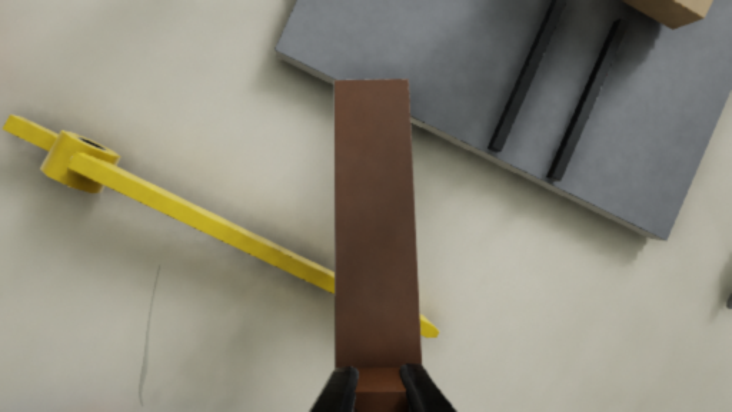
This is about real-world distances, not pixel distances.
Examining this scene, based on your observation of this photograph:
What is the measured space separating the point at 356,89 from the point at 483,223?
0.297 feet

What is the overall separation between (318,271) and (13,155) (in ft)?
0.413

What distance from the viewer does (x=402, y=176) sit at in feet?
0.421

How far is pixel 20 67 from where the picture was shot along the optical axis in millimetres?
163

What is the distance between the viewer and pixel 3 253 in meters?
0.164

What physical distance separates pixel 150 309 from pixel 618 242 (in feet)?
0.688

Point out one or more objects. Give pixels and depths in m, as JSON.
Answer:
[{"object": "lath", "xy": [85, 156], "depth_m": 0.144}, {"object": "wedge", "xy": [372, 289], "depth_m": 0.121}]

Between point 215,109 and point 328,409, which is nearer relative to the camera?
point 328,409

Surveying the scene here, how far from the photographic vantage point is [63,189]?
16.6 centimetres

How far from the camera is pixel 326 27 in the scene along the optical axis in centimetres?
16.7

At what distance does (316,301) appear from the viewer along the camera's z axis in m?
0.181

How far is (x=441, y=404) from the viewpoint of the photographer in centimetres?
9.1

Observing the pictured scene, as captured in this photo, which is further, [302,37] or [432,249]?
[432,249]

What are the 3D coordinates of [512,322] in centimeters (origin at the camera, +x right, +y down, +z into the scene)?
(6.7, 5.3, 19.4)

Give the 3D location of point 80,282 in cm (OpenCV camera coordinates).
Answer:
(-11.4, 3.0, 16.9)

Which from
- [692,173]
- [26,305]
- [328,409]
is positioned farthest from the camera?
[692,173]

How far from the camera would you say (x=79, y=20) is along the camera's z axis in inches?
6.49

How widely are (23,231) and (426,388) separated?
0.165 metres
